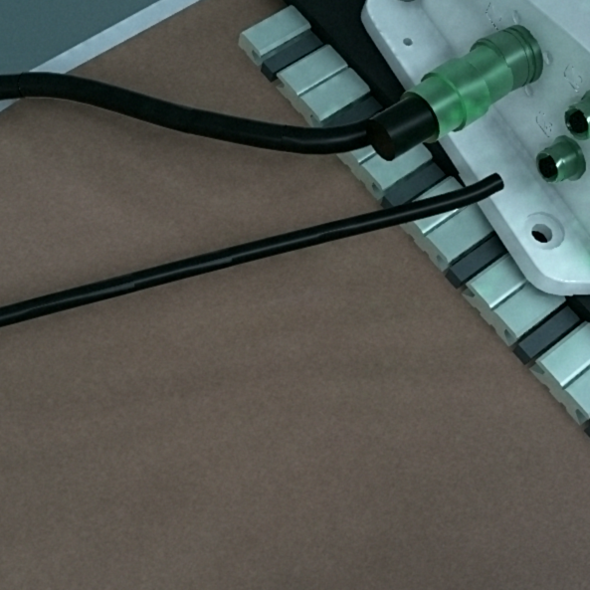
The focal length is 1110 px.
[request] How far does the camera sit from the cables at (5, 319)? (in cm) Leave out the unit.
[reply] 38.0
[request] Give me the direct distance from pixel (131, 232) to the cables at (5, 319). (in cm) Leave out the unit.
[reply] 7.3
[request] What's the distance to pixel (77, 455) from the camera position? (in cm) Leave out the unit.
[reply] 39.5
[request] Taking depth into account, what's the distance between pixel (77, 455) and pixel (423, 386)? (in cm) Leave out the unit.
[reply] 13.2
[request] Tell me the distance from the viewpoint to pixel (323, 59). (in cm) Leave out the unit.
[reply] 47.3
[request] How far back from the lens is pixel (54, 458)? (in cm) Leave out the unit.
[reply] 39.3
